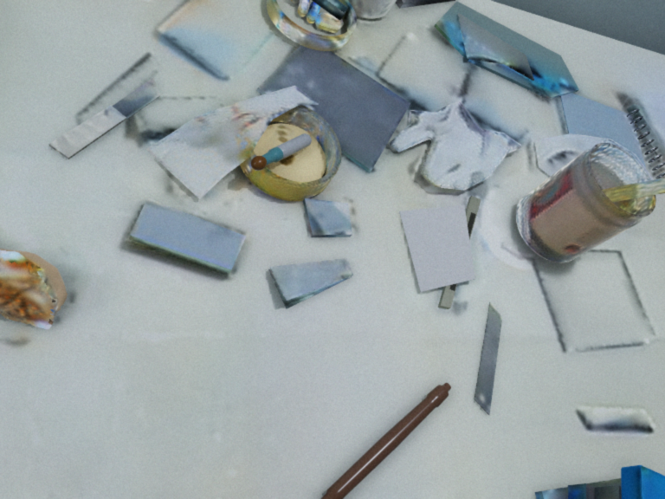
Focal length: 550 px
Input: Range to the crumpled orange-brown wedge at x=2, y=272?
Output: The crumpled orange-brown wedge at x=2, y=272 sits about 0.318 m away.
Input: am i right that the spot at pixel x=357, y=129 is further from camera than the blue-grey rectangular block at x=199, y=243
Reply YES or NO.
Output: YES
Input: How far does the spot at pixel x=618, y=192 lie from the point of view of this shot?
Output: Roughly 0.496 m from the viewpoint.
